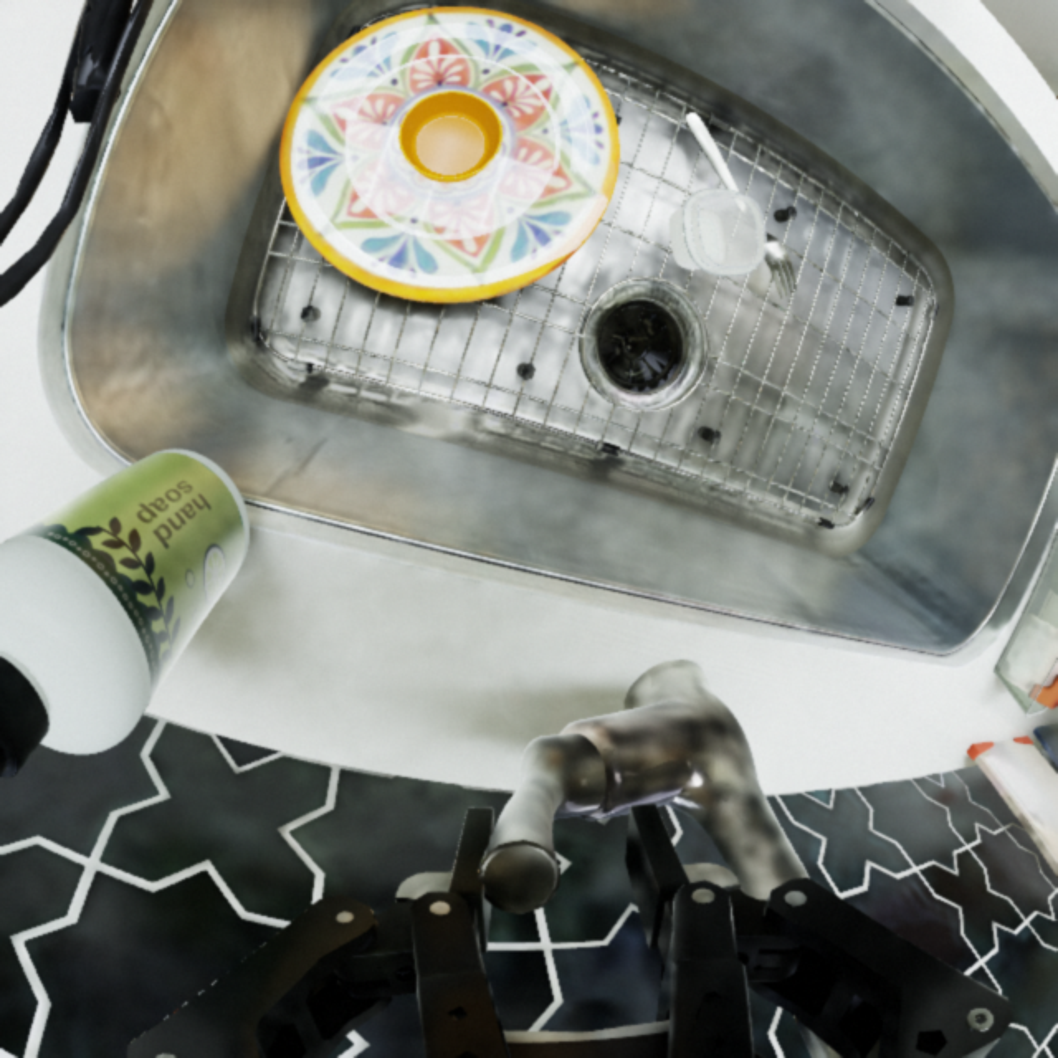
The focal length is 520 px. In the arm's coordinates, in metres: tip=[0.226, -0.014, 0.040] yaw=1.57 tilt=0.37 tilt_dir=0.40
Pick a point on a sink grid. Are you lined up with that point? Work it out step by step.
Sink grid: at (610, 448)
Where the gripper would land: (507, 613)
Offset right in the picture ≈ 0.116 m
Offset up in the picture ≈ 0.023 m
Picture right, in the arm's axes = (cos(yaw), sin(yaw)) = (cos(1.57), sin(1.57)) = (0.001, 1.000)
Picture up, in the arm's axes = (-sin(yaw), cos(yaw)) = (-1.000, 0.001)
Move = offset right * picture right + offset up * picture up = 0.116 * (0.001, 1.000) + 0.023 * (-1.000, 0.001) = (-0.023, 0.116) m
New position = tip + move = (0.226, -0.014) + (-0.023, 0.116) = (0.203, 0.102) m
Distance to move = sqrt((-0.023)^2 + 0.116^2) = 0.118 m
Lined up (within 0.02 m)? 0.118 >= 0.02, so no
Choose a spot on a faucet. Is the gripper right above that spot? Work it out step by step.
Faucet: at (637, 748)
Where the gripper would land: (507, 613)
Offset right in the picture ≈ 0.042 m
Offset up in the picture ≈ -0.025 m
Picture right, in the arm's axes = (cos(yaw), sin(yaw)) = (cos(1.57), sin(1.57)) = (0.001, 1.000)
Picture up, in the arm's axes = (-sin(yaw), cos(yaw)) = (-1.000, 0.001)
Move = offset right * picture right + offset up * picture up = 0.042 * (0.001, 1.000) + (-0.025) * (-1.000, 0.001) = (0.025, 0.042) m
New position = tip + move = (0.226, -0.014) + (0.025, 0.042) = (0.251, 0.028) m
Distance to move = sqrt(0.025^2 + 0.042^2) = 0.049 m
Lined up (within 0.02 m)? 0.049 >= 0.02, so no
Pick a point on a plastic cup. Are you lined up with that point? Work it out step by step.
Plastic cup: at (733, 217)
Where the gripper would land: (507, 613)
Offset right in the picture ≈ 0.214 m
Offset up in the picture ≈ 0.232 m
Picture right, in the arm's axes = (cos(yaw), sin(yaw)) = (cos(1.57), sin(1.57)) = (0.001, 1.000)
Picture up, in the arm's axes = (-sin(yaw), cos(yaw)) = (-1.000, 0.001)
Move = offset right * picture right + offset up * picture up = 0.214 * (0.001, 1.000) + 0.232 * (-1.000, 0.001) = (-0.232, 0.214) m
New position = tip + move = (0.226, -0.014) + (-0.232, 0.214) = (-0.006, 0.200) m
Distance to move = sqrt((-0.232)^2 + 0.214^2) = 0.316 m
Lined up (within 0.02 m)? 0.316 >= 0.02, so no
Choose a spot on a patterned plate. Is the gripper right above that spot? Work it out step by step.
Patterned plate: at (557, 149)
Where the gripper would land: (507, 613)
Offset right in the picture ≈ 0.066 m
Offset up in the picture ≈ 0.276 m
Picture right, in the arm's axes = (cos(yaw), sin(yaw)) = (cos(1.57), sin(1.57)) = (0.001, 1.000)
Picture up, in the arm's axes = (-sin(yaw), cos(yaw)) = (-1.000, 0.001)
Move = offset right * picture right + offset up * picture up = 0.066 * (0.001, 1.000) + 0.276 * (-1.000, 0.001) = (-0.276, 0.066) m
New position = tip + move = (0.226, -0.014) + (-0.276, 0.066) = (-0.050, 0.052) m
Distance to move = sqrt((-0.276)^2 + 0.066^2) = 0.284 m
Lined up (within 0.02 m)? 0.284 >= 0.02, so no
